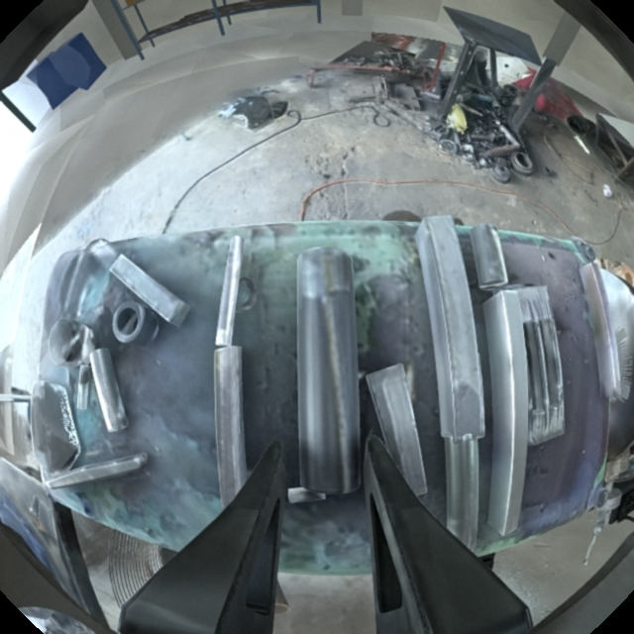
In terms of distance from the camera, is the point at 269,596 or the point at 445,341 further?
the point at 445,341

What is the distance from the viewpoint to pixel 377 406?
0.327ft

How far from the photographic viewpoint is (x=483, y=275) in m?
0.105

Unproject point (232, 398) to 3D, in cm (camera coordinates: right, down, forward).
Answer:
(-3.2, 3.1, 10.2)

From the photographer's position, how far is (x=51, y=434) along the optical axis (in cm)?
10.8

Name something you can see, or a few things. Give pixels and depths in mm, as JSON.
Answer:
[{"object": "short steel bar", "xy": [169, 308], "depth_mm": 112}, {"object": "round bar", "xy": [339, 384], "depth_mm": 95}, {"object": "long grey metal bar", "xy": [452, 355], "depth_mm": 98}, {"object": "dark steel block", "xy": [55, 429], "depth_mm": 110}, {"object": "square metal bar", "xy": [512, 386], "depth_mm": 92}]

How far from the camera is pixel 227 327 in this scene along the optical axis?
11.0 centimetres

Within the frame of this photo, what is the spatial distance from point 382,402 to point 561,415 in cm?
8.6

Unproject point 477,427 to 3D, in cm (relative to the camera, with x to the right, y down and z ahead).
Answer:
(6.1, 4.2, 9.2)

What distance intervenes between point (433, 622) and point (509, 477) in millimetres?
86

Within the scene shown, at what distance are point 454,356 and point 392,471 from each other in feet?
0.161

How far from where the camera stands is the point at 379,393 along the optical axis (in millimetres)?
100

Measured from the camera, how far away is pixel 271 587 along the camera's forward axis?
0.197 ft

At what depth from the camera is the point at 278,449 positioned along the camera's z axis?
8.6cm

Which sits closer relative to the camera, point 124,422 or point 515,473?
point 515,473

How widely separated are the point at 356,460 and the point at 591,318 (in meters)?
0.153

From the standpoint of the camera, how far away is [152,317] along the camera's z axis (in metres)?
0.118

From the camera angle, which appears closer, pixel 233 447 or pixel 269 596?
pixel 269 596
